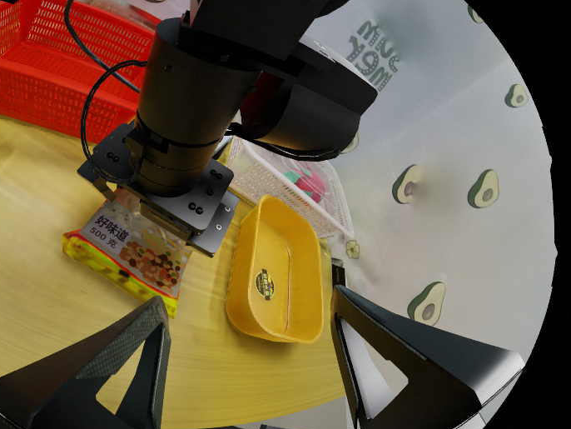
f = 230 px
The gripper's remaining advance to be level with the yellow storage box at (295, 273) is twenty-seven centimetres.
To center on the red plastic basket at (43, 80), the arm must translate left.
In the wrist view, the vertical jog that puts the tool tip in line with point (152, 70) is ten centimetres up.
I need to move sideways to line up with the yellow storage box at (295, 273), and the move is ten centimetres to the right.
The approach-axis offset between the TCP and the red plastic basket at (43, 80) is eleven centimetres.
